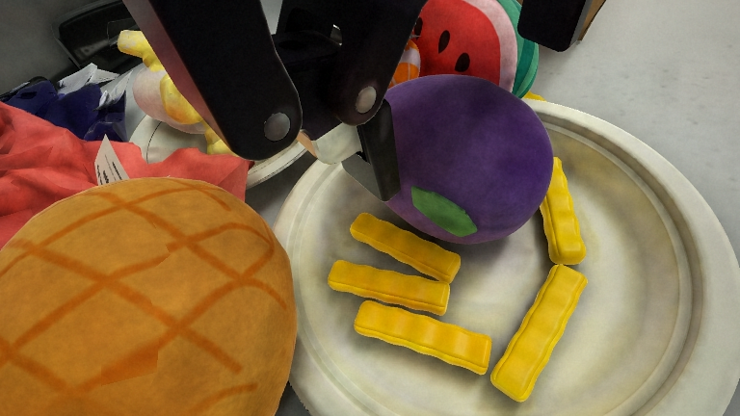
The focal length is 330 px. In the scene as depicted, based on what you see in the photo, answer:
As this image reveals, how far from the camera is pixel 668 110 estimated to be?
0.178 metres

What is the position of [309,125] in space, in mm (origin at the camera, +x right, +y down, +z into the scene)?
(-12, -16, 66)

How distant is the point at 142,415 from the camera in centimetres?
6.8

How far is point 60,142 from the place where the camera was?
0.185 m

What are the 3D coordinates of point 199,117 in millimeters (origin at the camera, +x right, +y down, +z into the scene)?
(-98, -52, 191)

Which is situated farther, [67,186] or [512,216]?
[67,186]

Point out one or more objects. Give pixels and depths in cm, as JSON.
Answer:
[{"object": "purple round plushie", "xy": [472, 158], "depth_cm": 11.1}, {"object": "toy fry", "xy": [375, 324], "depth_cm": 13.1}]

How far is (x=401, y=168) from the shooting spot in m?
0.123

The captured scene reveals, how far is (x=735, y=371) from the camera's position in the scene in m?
0.095

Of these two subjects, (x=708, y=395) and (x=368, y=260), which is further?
(x=368, y=260)

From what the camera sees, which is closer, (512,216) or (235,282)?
(235,282)

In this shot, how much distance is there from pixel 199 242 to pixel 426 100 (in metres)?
0.088

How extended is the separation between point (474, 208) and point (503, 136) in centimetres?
2.6

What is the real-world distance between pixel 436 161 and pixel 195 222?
0.252 ft

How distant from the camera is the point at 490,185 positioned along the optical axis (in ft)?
0.365

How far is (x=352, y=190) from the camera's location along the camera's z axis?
0.605ft

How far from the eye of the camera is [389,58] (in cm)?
6.2

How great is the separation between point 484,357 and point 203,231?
0.099 m
